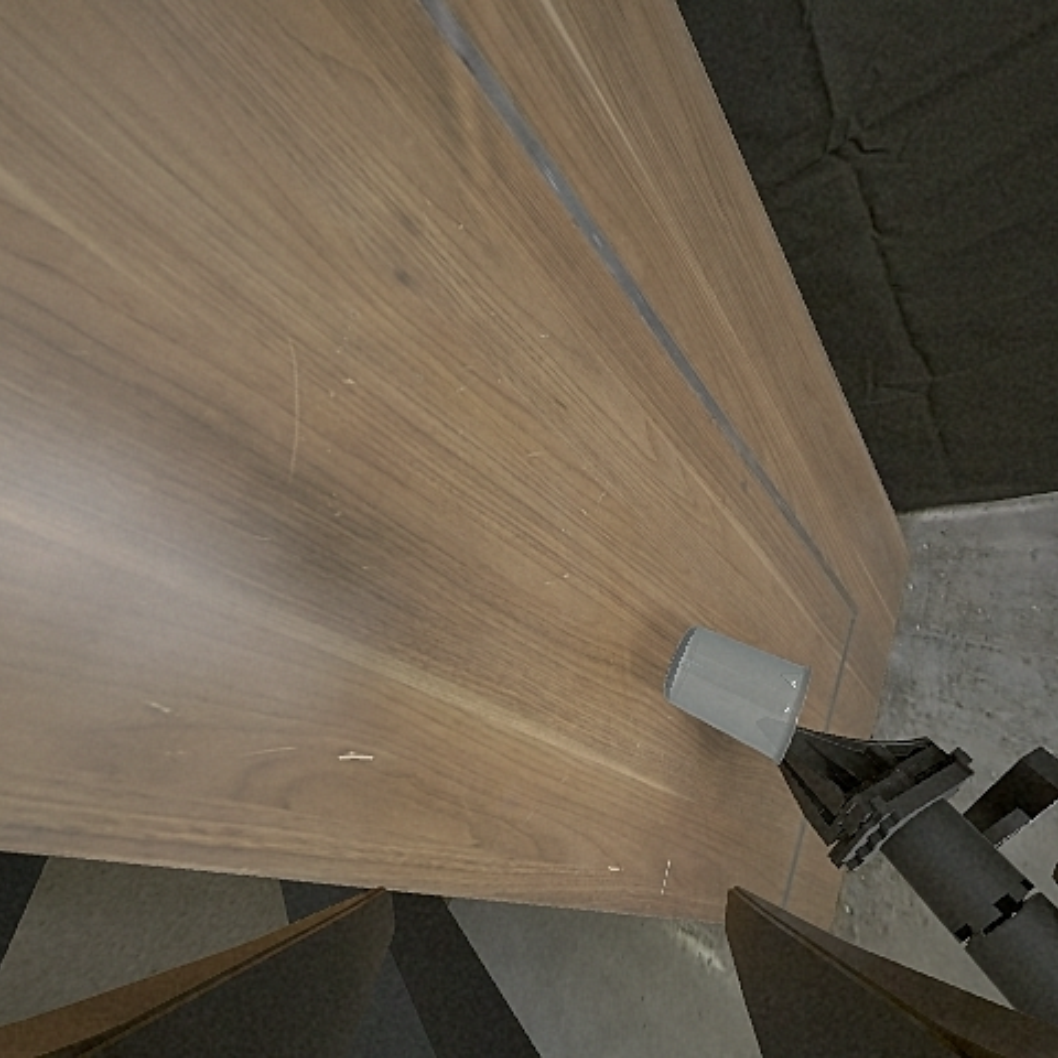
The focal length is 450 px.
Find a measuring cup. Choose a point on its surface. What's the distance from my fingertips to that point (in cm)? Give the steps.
Where the fingertips would meet: at (560, 903), depth ≈ 9.8 cm
Measuring cup: at (743, 706), depth ≈ 32.1 cm
Forward = object depth - fingertip depth = 32.1 - 9.8 = 22.3 cm
Right of the fingertips ≈ 12.0 cm
Down from the fingertips ≈ 4.5 cm
Distance = √(forward² + right² + down²) = √(22.3² + 12.0² + 4.5²) = 25.7 cm
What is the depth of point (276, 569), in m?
0.229
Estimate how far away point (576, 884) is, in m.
0.369
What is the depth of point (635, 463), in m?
0.401
